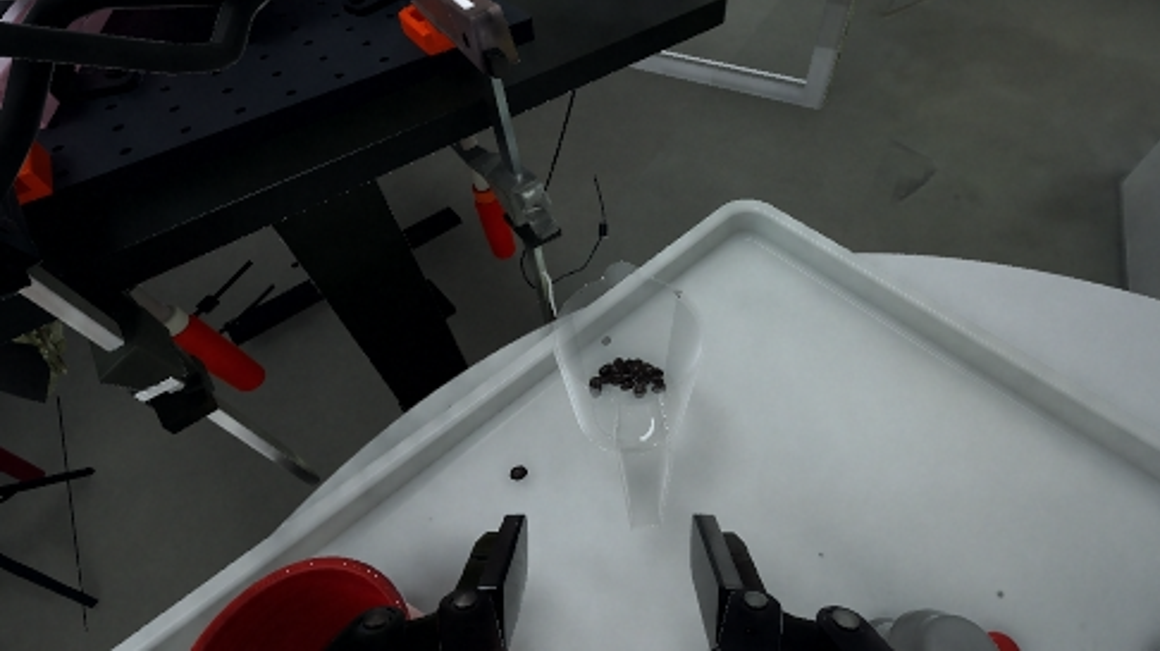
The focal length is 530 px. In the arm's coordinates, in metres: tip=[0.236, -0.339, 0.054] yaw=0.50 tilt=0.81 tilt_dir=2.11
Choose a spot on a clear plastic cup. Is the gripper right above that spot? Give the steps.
Clear plastic cup: at (581, 335)
Spot straight below the gripper: (621, 610)
Error right in the picture ≈ -0.022 m
Error up in the picture ≈ 0.139 m
Picture right, in the arm's axes = (cos(yaw), sin(yaw)) = (cos(0.50), sin(0.50)) = (0.878, 0.479)
Picture up, in the arm's axes = (-sin(yaw), cos(yaw)) = (-0.479, 0.878)
Move = error right * picture right + error up * picture up = -0.022 * (0.878, 0.479) + 0.139 * (-0.479, 0.878) = (-0.086, 0.112) m
Target = tip + move = (0.236, -0.339) + (-0.086, 0.112) = (0.150, -0.227) m
Length of the move = sqrt((-0.086)^2 + 0.112^2) = 0.141 m
Lined up (within 0.02 m)? 0.141 >= 0.02, so no
